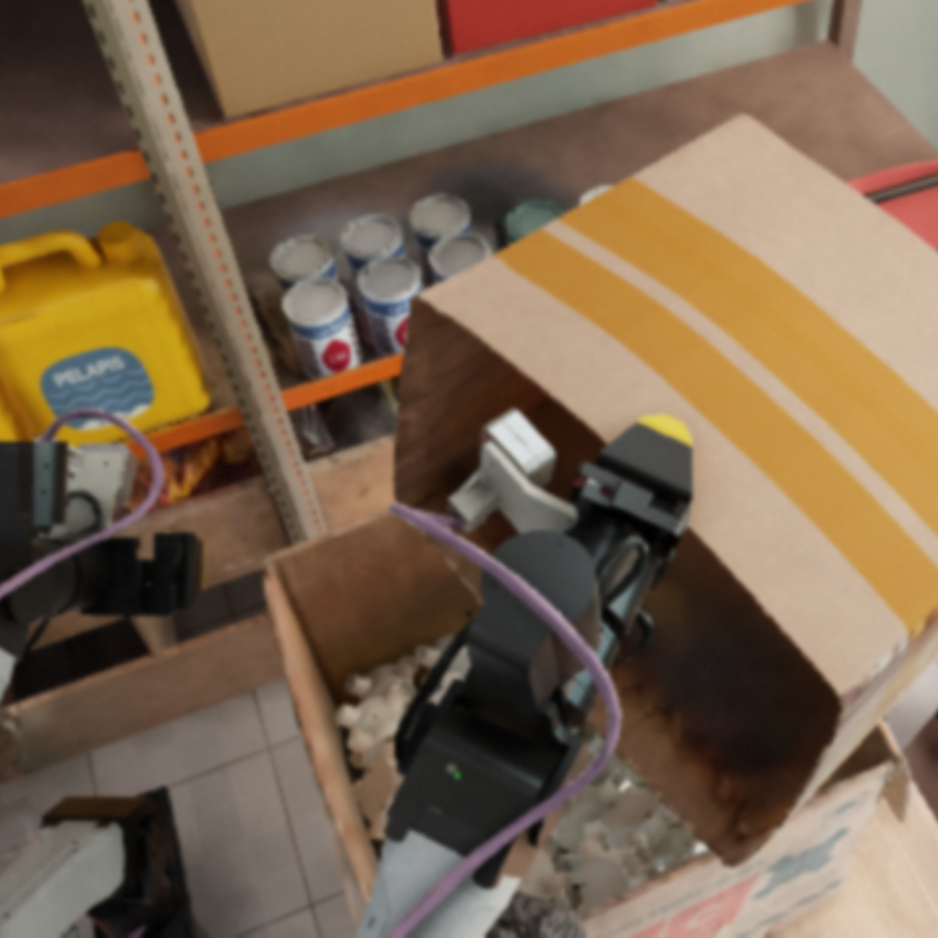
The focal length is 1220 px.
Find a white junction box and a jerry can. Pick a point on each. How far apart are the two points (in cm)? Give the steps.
White junction box: pixel (382, 711), depth ≈ 135.4 cm
Jerry can: pixel (37, 312), depth ≈ 149.7 cm
Gap in the image plane ≈ 64.0 cm
Depth gap = 149.7 - 135.4 = 14.3 cm
Total distance = √(gap in the image plane² + depth gap²) = √(64.0² + 14.3²) = 65.6 cm
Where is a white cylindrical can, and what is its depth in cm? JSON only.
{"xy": [299, 254], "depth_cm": 177.2}
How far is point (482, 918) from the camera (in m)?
0.602
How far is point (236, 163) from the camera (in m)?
2.026
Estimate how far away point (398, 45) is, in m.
1.459
